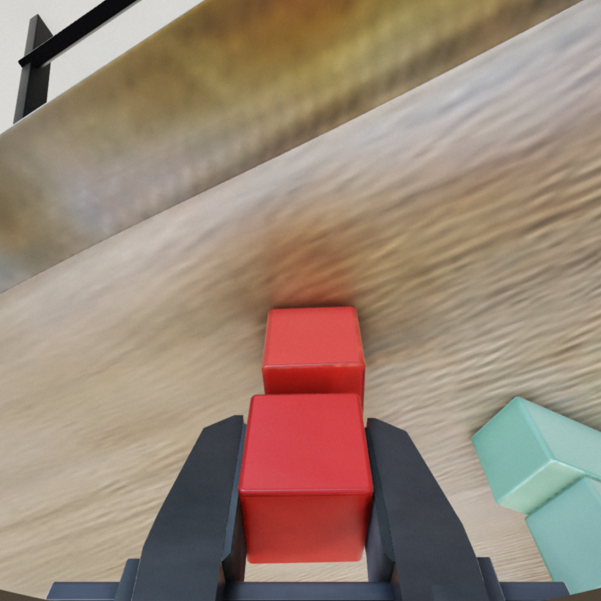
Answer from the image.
Please tell me the depth of pixel (112, 114) as seen from the camera. I need it in mm.
Answer:
105 millimeters
Along the viewing direction, how far away is pixel (187, 299) (mm)?
Answer:
140 millimeters
Pixel (286, 142) and pixel (240, 250): how much farther off is the second one (mm)?
Answer:
22 millimeters
